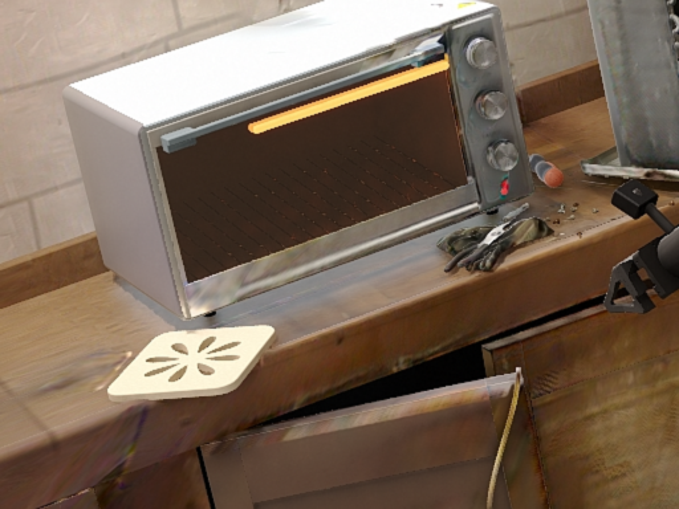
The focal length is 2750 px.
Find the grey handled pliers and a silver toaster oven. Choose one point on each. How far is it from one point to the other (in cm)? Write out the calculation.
Grey handled pliers: pixel (496, 233), depth ≈ 381.4 cm
Silver toaster oven: pixel (223, 117), depth ≈ 366.7 cm
Gap in the image plane ≈ 40.4 cm
Depth gap = 381.4 − 366.7 = 14.7 cm
Straight-line distance = √(gap in the image plane² + depth gap²) = √(40.4² + 14.7²) = 43.0 cm
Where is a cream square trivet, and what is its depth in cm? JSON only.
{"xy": [155, 367], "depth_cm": 362.9}
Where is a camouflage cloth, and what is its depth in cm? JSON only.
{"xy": [532, 228], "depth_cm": 380.9}
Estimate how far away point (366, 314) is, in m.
3.680
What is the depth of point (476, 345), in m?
4.309
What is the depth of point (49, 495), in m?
3.529
